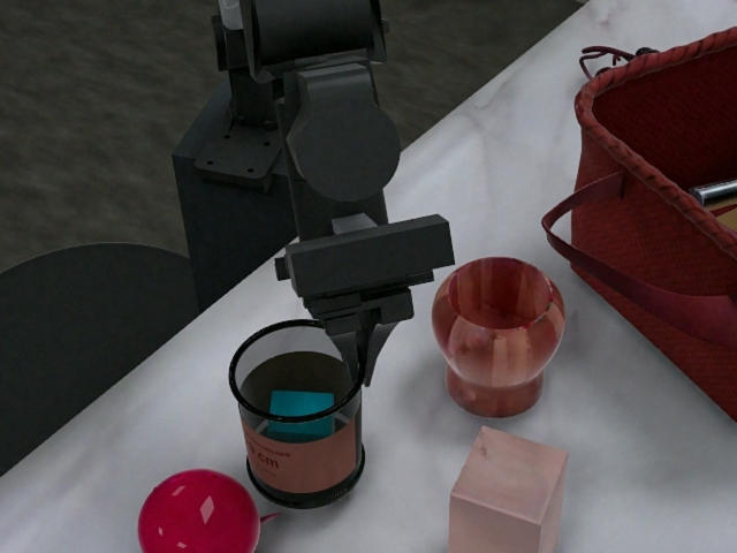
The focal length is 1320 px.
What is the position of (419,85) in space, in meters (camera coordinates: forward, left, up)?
(2.527, -0.098, 0.365)

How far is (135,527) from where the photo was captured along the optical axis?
93.2cm

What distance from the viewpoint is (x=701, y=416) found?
0.986 meters

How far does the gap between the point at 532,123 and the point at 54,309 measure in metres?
0.836

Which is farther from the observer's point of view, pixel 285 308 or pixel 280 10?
pixel 285 308

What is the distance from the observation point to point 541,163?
1209 mm

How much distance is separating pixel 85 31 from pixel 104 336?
112.3 centimetres

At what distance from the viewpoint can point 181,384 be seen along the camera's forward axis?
1030mm

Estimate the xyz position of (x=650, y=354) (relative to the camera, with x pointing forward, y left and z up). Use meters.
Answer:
(1.033, -0.221, -0.061)

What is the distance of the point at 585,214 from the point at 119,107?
1.637 meters

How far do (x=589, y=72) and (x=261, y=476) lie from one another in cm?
60.2

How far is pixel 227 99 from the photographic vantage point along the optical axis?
4.269 feet

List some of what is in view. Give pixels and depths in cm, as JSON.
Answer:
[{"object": "pink wooden block", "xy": [517, 471], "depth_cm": 82.8}, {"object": "reddish-brown rounded vessel", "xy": [494, 351], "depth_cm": 92.5}]

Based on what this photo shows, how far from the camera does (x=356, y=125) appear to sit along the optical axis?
0.715 metres

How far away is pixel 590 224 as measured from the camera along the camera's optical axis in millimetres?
1031

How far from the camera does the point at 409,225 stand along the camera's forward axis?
0.739 m

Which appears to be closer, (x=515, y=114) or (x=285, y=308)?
(x=285, y=308)

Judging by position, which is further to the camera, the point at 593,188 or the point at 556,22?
the point at 556,22
